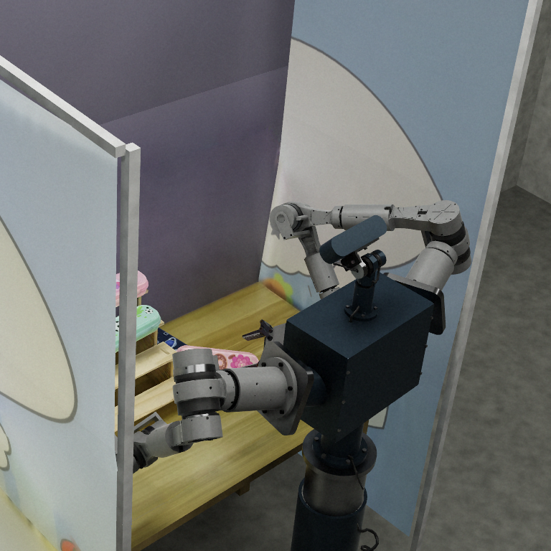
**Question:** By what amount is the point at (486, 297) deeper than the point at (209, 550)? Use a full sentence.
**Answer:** Taking the point at (209, 550) as the reference, the point at (486, 297) is farther away by 1.2 m.

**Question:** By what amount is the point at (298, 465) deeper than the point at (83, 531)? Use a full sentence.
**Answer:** Taking the point at (83, 531) as the reference, the point at (298, 465) is farther away by 1.5 m.

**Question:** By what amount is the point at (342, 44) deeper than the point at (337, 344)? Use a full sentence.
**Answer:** Taking the point at (337, 344) as the reference, the point at (342, 44) is farther away by 0.6 m.

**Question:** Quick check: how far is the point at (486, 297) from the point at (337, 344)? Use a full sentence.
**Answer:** The actual distance between the point at (486, 297) and the point at (337, 344) is close to 2.6 m.

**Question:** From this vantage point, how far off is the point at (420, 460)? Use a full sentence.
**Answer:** The range from the camera to the point at (420, 460) is 3.2 m.

